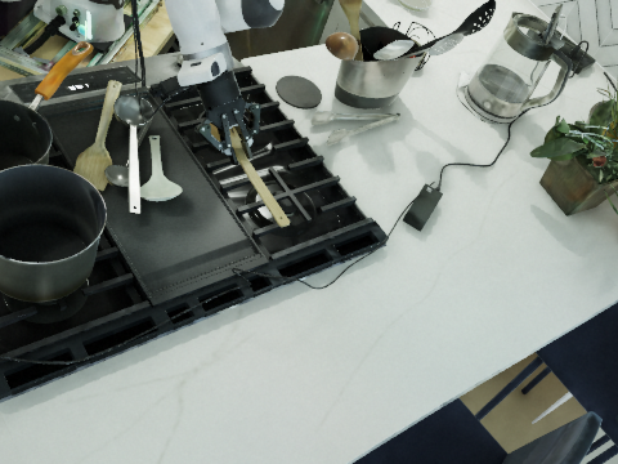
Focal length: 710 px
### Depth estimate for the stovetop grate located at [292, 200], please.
4.6 ft

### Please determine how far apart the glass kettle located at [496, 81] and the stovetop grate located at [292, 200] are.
2.2 ft

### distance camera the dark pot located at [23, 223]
3.9 ft

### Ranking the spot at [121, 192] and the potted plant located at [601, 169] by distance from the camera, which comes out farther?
the potted plant located at [601, 169]

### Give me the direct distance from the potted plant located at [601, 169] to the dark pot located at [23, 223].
4.0 ft

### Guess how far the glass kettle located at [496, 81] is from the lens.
5.8 ft

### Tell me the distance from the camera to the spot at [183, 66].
4.2 ft

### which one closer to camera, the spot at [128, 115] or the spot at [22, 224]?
the spot at [22, 224]

